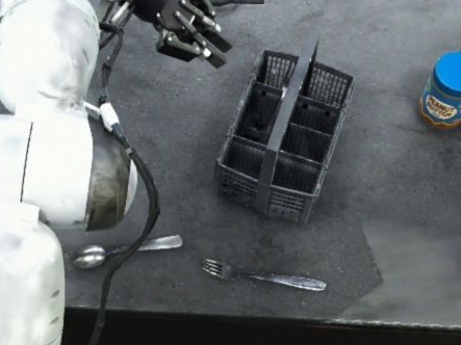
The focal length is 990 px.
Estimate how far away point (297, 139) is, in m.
1.519
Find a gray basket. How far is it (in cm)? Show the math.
Location: (297, 127)
Edges: (255, 212), (317, 32)
Size in pixels = √((317 − 255)² + (212 − 32)²) = 190 px
Physical size ≈ 28.9 cm
Depth = focal length × physical size ÷ size in pixels = 990 × 28.9 ÷ 190 = 150.6 cm
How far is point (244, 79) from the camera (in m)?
1.656
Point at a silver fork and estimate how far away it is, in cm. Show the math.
Location: (228, 274)
Edges: (208, 267), (322, 289)
Size in pixels = √((322 − 208)² + (289 − 267)²) = 116 px
Physical size ≈ 17.1 cm
Depth = focal length × physical size ÷ size in pixels = 990 × 17.1 ÷ 116 = 145.9 cm
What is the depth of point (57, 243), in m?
0.948
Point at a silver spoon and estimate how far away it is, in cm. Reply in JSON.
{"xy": [83, 259], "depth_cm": 149.7}
